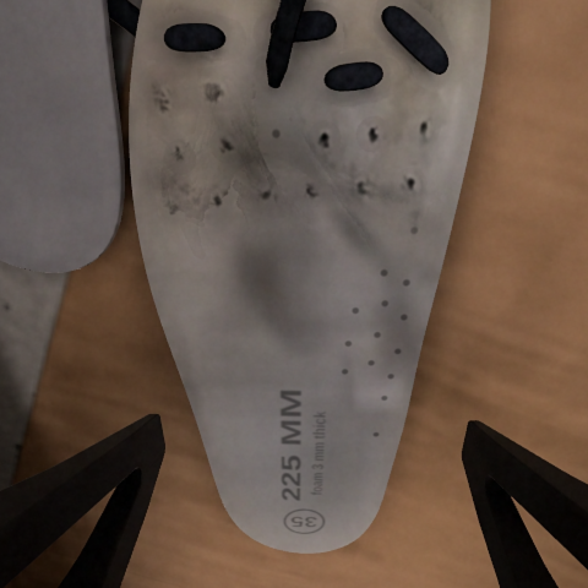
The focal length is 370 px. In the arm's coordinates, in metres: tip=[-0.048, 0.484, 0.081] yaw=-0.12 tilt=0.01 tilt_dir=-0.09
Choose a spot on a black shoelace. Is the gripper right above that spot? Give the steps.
Black shoelace: pixel (284, 36)
Spot straight below the gripper: (313, 411)
Gap right in the picture ≈ -0.007 m
Gap up in the picture ≈ 0.101 m
Picture right, in the arm's axes = (cos(yaw), sin(yaw)) = (cos(-0.12), sin(-0.12)) = (0.993, -0.120)
Picture up, in the arm's axes = (-sin(yaw), cos(yaw)) = (0.120, 0.993)
Move = gap right × picture right + gap up × picture up = -0.007 × (0.993, -0.120) + 0.101 × (0.120, 0.993) = (0.005, 0.101) m
New position = tip + move = (-0.048, 0.484) + (0.005, 0.101) = (-0.043, 0.585) m
Length of the move = √(0.005² + 0.101²) = 0.101 m
Lined up (within 0.02 m)? 0.101 ≥ 0.02, so no
